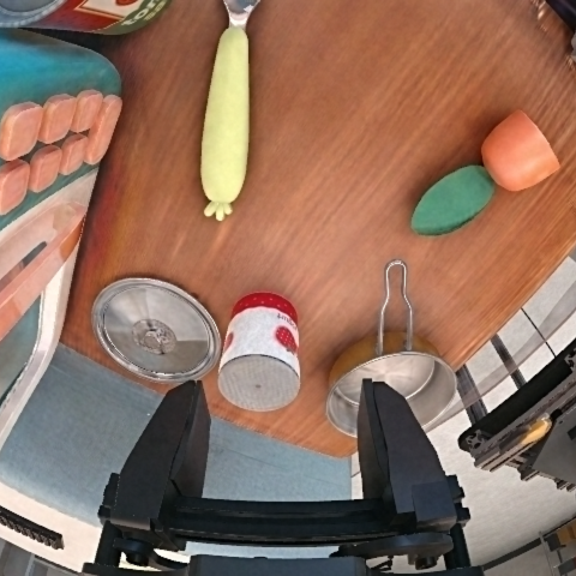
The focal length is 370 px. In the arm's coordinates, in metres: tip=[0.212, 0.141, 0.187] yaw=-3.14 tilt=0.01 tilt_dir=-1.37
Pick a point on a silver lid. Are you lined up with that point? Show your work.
Silver lid: pixel (142, 335)
Spot straight below the gripper: (285, 248)
Error right in the image ≈ -0.103 m
Error up in the image ≈ -0.065 m
Image right, in the arm's axes = (cos(yaw), sin(yaw)) = (cos(-3.14), sin(-3.14)) = (-1.000, -0.002)
Image up, in the arm's axes = (-sin(yaw), cos(yaw)) = (0.002, -1.000)
Move = error right × image right + error up × image up = -0.103 × (-1.000, -0.002) + (-0.065) × (0.002, -1.000) = (0.103, 0.065) m
Target = tip + move = (0.212, 0.141) + (0.103, 0.065) = (0.315, 0.206) m
Distance to move = √(0.103² + 0.065²) = 0.122 m
Lined up (within 0.02 m)? 0.122 ≥ 0.02, so no
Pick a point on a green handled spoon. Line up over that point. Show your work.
Green handled spoon: pixel (229, 106)
Spot straight below the gripper: (285, 248)
Error right in the image ≈ -0.026 m
Error up in the image ≈ 0.084 m
Image right, in the arm's axes = (cos(yaw), sin(yaw)) = (cos(-3.14), sin(-3.14)) = (-1.000, -0.002)
Image up, in the arm's axes = (-sin(yaw), cos(yaw)) = (0.002, -1.000)
Move = error right × image right + error up × image up = -0.026 × (-1.000, -0.002) + 0.084 × (0.002, -1.000) = (0.026, -0.084) m
Target = tip + move = (0.212, 0.141) + (0.026, -0.084) = (0.238, 0.057) m
Distance to move = √(0.026² + (-0.084)²) = 0.088 m
Lined up already (within 0.02 m)? 0.088 ≥ 0.02, so no
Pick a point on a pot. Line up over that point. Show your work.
Pot: pixel (421, 391)
Spot straight below the gripper: (285, 248)
Error right in the image ≈ 0.111 m
Error up in the image ≈ -0.127 m
Image right, in the arm's axes = (cos(yaw), sin(yaw)) = (cos(-3.14), sin(-3.14)) = (-1.000, -0.002)
Image up, in the arm's axes = (-sin(yaw), cos(yaw)) = (0.002, -1.000)
Move = error right × image right + error up × image up = 0.111 × (-1.000, -0.002) + (-0.127) × (0.002, -1.000) = (-0.111, 0.127) m
Target = tip + move = (0.212, 0.141) + (-0.111, 0.127) = (0.101, 0.268) m
Distance to move = √((-0.111)² + 0.127²) = 0.169 m
Lined up already (within 0.02 m)? 0.169 ≥ 0.02, so no
